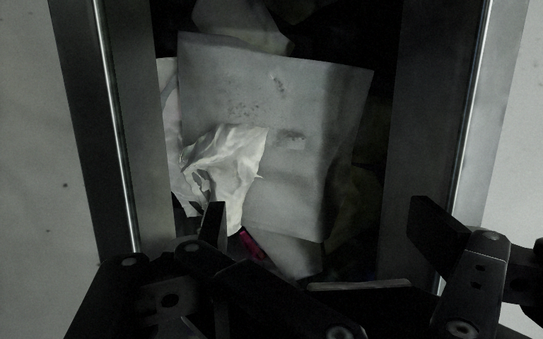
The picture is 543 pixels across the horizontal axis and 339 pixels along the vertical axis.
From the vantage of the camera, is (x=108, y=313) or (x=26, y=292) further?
(x=26, y=292)

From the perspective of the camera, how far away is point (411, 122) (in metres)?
0.200

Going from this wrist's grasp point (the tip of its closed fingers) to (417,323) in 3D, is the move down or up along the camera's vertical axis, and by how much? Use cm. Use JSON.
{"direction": "down", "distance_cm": 1.8}

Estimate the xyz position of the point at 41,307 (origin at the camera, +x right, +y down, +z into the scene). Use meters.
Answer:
(-0.115, 0.069, 0.169)

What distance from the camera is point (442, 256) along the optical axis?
0.132m

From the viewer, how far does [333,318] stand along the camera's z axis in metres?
0.074

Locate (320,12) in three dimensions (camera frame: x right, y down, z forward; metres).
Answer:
(0.062, -0.199, 0.427)

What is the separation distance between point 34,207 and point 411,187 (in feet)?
0.651

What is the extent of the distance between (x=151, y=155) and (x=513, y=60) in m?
0.179

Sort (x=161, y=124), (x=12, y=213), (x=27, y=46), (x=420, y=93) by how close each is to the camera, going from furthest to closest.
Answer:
1. (x=161, y=124)
2. (x=420, y=93)
3. (x=12, y=213)
4. (x=27, y=46)

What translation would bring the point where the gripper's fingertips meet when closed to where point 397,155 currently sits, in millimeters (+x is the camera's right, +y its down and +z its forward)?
(61, -28, 49)

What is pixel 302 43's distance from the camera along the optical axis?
0.436 metres

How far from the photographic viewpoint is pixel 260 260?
1.313 ft

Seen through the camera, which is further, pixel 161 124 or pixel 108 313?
pixel 161 124

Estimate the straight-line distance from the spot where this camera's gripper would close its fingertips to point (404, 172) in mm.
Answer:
76

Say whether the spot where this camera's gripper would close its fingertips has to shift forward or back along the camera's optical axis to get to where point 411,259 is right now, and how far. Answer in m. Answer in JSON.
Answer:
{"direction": "forward", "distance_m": 0.036}

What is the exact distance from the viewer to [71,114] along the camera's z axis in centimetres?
13.9

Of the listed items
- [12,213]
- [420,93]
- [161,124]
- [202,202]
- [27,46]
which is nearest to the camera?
[27,46]

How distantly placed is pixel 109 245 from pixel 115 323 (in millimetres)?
89

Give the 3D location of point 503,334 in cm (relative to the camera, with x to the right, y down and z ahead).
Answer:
(5.4, 3.8, 7.8)

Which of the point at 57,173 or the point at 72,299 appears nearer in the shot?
the point at 57,173

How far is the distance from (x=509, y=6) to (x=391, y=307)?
13.0 centimetres

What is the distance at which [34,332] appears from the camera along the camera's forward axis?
0.174 meters

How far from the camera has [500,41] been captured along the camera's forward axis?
14.0 cm

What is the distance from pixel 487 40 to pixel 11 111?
0.198 m

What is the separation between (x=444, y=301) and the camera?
78 millimetres

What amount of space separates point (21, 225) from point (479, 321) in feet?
0.586
